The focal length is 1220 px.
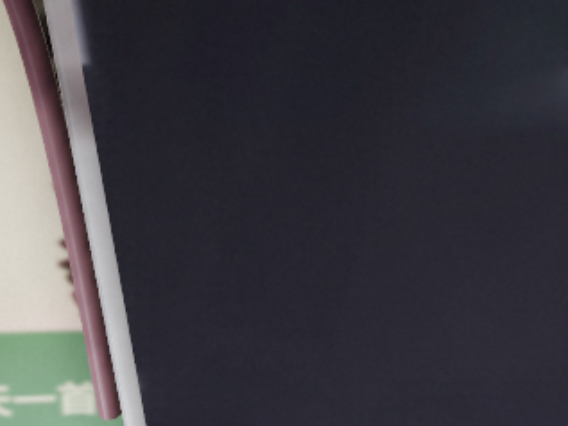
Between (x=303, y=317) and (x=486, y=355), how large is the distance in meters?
0.032

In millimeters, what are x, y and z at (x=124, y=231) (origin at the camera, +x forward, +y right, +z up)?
(192, -25, -3)

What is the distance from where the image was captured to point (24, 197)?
7.97 inches

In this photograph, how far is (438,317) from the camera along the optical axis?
0.658 ft

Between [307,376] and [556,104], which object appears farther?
[307,376]

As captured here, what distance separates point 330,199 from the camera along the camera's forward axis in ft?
0.620

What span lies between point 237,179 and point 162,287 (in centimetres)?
2.4

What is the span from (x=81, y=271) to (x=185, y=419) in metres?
0.032

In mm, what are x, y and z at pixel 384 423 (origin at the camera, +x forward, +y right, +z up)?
(212, 18, -37)

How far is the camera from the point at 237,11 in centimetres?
17.3

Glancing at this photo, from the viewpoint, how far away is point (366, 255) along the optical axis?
0.637 feet

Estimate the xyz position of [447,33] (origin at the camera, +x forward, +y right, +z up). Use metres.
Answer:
(0.175, 0.023, 0.026)

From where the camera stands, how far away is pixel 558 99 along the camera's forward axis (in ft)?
0.591

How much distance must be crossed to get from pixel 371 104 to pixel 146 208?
0.127ft

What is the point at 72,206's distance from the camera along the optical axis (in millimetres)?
198

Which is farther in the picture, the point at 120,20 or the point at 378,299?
the point at 378,299

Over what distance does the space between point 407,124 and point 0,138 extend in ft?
0.215

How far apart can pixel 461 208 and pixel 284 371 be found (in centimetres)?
4.2

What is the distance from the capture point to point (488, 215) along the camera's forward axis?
190 millimetres

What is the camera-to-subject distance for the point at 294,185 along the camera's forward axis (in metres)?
0.188
